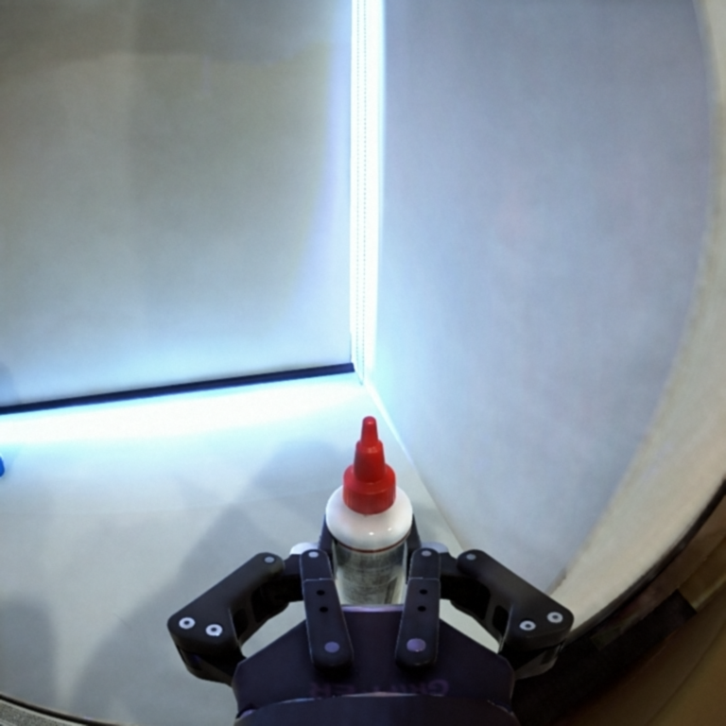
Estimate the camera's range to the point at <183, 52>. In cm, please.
Approx. 27 centimetres

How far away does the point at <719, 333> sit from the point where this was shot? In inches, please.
Approx. 4 inches

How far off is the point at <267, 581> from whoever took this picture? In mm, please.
Approx. 121 millimetres

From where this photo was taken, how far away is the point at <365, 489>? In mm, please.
Approx. 138 millimetres

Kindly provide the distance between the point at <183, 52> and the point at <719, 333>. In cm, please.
Approx. 55 centimetres

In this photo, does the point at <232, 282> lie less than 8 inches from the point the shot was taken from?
No

